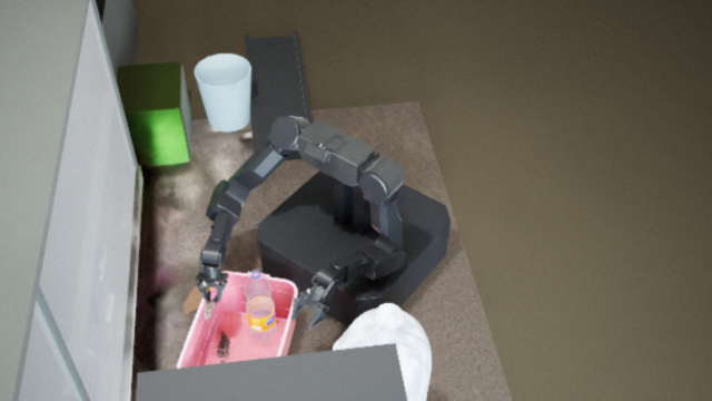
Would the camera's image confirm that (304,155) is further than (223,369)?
Yes

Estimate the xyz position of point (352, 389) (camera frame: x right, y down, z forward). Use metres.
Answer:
(-0.010, 0.489, 2.048)

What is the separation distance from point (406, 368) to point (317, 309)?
1.501 feet

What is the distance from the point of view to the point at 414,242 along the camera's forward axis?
10.135 ft

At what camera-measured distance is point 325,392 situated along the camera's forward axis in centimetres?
204.0

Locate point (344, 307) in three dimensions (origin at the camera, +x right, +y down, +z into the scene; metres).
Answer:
(-0.044, 0.406, 2.984)

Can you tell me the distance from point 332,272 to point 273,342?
1.657 feet

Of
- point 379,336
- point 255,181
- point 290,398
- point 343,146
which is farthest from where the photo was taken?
point 255,181

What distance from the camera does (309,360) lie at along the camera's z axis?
2109mm

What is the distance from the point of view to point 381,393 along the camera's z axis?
2039 mm

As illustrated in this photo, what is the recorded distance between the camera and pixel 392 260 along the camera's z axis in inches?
112.79

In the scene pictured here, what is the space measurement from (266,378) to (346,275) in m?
0.76

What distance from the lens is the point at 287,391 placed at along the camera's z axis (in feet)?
6.70

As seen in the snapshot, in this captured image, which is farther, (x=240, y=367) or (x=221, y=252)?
(x=221, y=252)

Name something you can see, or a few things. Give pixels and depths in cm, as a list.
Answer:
- clear plastic bottle [258, 315]: 289.9 cm

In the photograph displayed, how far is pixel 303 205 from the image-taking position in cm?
322.6

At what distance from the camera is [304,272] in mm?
3014

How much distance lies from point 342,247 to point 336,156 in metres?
0.50
